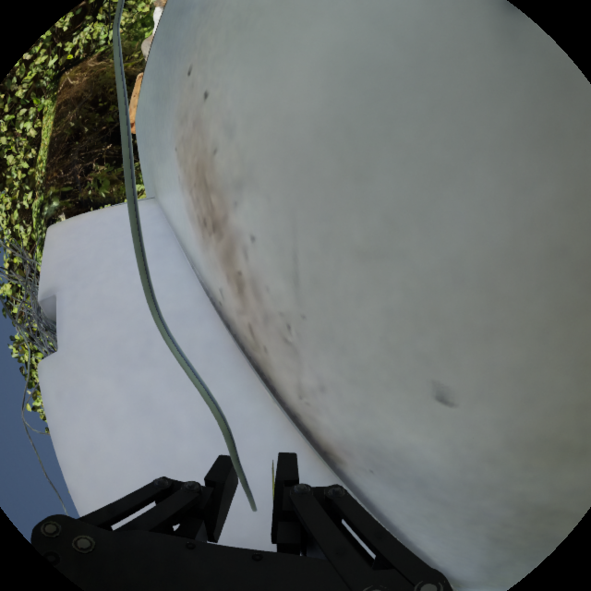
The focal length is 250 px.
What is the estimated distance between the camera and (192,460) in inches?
5.58

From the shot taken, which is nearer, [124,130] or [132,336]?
[124,130]

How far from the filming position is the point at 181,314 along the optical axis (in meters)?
0.22

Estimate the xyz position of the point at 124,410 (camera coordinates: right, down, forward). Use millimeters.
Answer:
(-133, 89, 148)

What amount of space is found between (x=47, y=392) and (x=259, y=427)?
190mm

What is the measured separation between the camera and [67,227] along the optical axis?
245 mm

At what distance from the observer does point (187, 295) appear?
0.23 m

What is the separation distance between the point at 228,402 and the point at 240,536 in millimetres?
106

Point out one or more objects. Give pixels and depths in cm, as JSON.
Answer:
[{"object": "bent wire", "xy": [244, 482], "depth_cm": 6.8}]

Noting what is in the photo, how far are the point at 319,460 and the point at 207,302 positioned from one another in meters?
0.17

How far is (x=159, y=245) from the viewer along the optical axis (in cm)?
26.7

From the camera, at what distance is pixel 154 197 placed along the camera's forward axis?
0.33 metres

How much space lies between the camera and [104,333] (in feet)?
0.59

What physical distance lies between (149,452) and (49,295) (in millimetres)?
203

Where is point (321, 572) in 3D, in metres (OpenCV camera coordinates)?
(0.005, 0.055, 0.027)

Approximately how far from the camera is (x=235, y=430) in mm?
165

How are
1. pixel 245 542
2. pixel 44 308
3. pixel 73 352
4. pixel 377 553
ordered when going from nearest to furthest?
pixel 377 553, pixel 245 542, pixel 73 352, pixel 44 308

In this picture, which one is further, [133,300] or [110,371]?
[133,300]
